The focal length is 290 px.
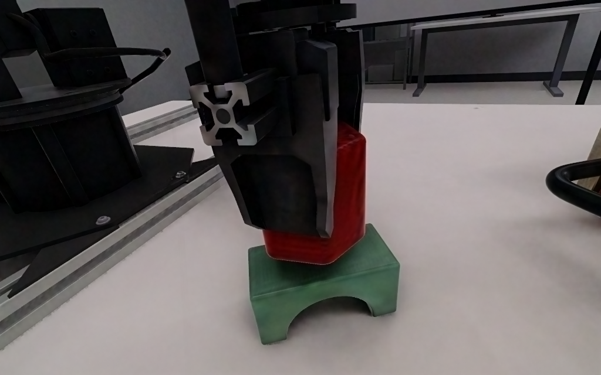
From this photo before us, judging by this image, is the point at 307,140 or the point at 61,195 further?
the point at 61,195

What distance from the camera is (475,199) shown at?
0.652 ft

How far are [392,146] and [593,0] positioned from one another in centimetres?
160.1

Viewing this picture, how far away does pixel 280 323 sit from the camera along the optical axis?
11.7 cm

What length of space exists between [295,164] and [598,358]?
0.131 m

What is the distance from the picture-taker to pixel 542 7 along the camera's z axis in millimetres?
1272

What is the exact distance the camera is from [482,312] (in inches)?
4.91

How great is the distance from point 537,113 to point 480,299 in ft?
1.035

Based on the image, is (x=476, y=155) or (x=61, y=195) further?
(x=476, y=155)

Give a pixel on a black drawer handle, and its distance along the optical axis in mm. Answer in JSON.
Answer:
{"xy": [571, 194], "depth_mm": 124}

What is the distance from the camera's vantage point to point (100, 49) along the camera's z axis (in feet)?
0.577

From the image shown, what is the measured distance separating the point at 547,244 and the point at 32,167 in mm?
303

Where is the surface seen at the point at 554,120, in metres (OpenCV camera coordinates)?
(0.274, -0.072, 0.312)

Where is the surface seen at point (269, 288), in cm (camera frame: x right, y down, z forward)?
(-1.2, 3.8, 11.0)

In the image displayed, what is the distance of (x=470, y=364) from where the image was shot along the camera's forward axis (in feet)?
0.351

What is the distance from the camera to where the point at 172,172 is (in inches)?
9.11

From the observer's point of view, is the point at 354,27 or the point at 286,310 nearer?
the point at 286,310

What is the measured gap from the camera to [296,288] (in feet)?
0.358
